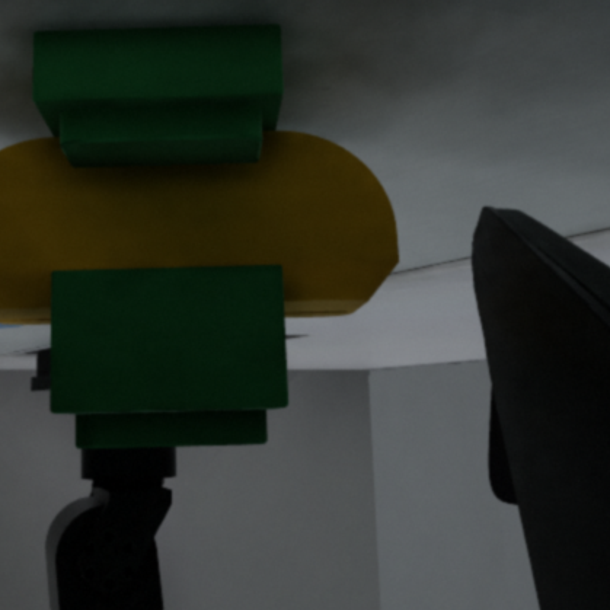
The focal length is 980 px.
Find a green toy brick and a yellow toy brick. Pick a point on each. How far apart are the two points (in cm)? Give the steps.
Green toy brick: at (136, 366), depth ≈ 13.2 cm
Yellow toy brick: at (345, 211), depth ≈ 13.7 cm
Gap in the image plane ≈ 3.6 cm
Depth gap = 13.7 - 13.2 = 0.5 cm
Straight-line distance = sqrt(gap in the image plane^2 + depth gap^2) = sqrt(3.6^2 + 0.5^2) = 3.6 cm
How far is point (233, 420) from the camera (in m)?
0.13
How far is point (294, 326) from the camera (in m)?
0.56
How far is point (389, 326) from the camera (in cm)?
57.0
